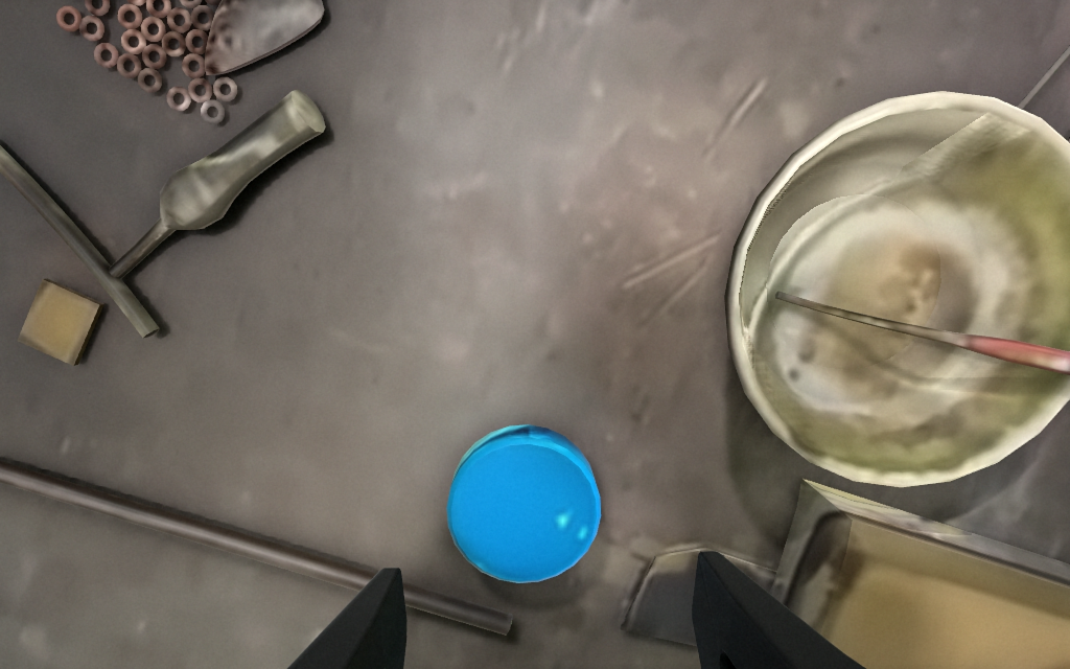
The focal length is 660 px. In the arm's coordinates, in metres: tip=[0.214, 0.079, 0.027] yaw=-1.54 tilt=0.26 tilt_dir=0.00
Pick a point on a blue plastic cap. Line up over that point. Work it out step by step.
Blue plastic cap: at (494, 520)
Where the gripper would land: (542, 518)
Error right in the image: about -0.010 m
Error up in the image: about 0.000 m
Image right, in the arm's axes = (cos(yaw), sin(yaw)) = (cos(-1.54), sin(-1.54)) = (0.031, -1.000)
Image up, in the arm's axes = (-sin(yaw), cos(yaw)) = (1.000, 0.031)
Move = error right * image right + error up * image up = -0.010 * (0.031, -1.000) + 0.000 * (1.000, 0.031) = (0.000, 0.010) m
Target = tip + move = (0.214, 0.079) + (0.000, 0.010) = (0.214, 0.089) m
Length of the move = sqrt(0.000^2 + 0.010^2) = 0.010 m
Lined up to begin with (within 0.02 m)? 0.010 < 0.02, so yes
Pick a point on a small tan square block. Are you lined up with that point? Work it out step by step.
Small tan square block: at (59, 323)
Where the gripper would land: (542, 518)
Error right in the image: about -0.099 m
Error up in the image: about 0.041 m
Image right, in the arm's axes = (cos(yaw), sin(yaw)) = (cos(-1.54), sin(-1.54)) = (0.031, -1.000)
Image up, in the arm's axes = (-sin(yaw), cos(yaw)) = (1.000, 0.031)
Move = error right * image right + error up * image up = -0.099 * (0.031, -1.000) + 0.041 * (1.000, 0.031) = (0.038, 0.100) m
Target = tip + move = (0.214, 0.079) + (0.038, 0.100) = (0.252, 0.179) m
Length of the move = sqrt(0.038^2 + 0.100^2) = 0.107 m
Lined up (within 0.02 m)? 0.107 >= 0.02, so no
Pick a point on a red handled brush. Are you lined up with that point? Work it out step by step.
Red handled brush: at (1005, 345)
Where the gripper would land: (542, 518)
Error right in the image: about 0.082 m
Error up in the image: about 0.037 m
Image right, in the arm's axes = (cos(yaw), sin(yaw)) = (cos(-1.54), sin(-1.54)) = (0.031, -1.000)
Image up, in the arm's axes = (-sin(yaw), cos(yaw)) = (1.000, 0.031)
Move = error right * image right + error up * image up = 0.082 * (0.031, -1.000) + 0.037 * (1.000, 0.031) = (0.040, -0.081) m
Target = tip + move = (0.214, 0.079) + (0.040, -0.081) = (0.254, -0.002) m
Length of the move = sqrt(0.040^2 + (-0.081)^2) = 0.090 m
Lined up (within 0.02 m)? 0.090 >= 0.02, so no
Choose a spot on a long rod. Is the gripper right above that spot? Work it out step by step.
Long rod: at (273, 554)
Where the gripper would land: (542, 518)
Error right in the image: about -0.058 m
Error up in the image: about -0.009 m
Image right, in the arm's axes = (cos(yaw), sin(yaw)) = (cos(-1.54), sin(-1.54)) = (0.031, -1.000)
Image up, in the arm's axes = (-sin(yaw), cos(yaw)) = (1.000, 0.031)
Move = error right * image right + error up * image up = -0.058 * (0.031, -1.000) + (-0.009) * (1.000, 0.031) = (-0.011, 0.058) m
Target = tip + move = (0.214, 0.079) + (-0.011, 0.058) = (0.203, 0.137) m
Length of the move = sqrt((-0.011)^2 + 0.058^2) = 0.059 m
Lined up (within 0.02 m)? 0.059 >= 0.02, so no
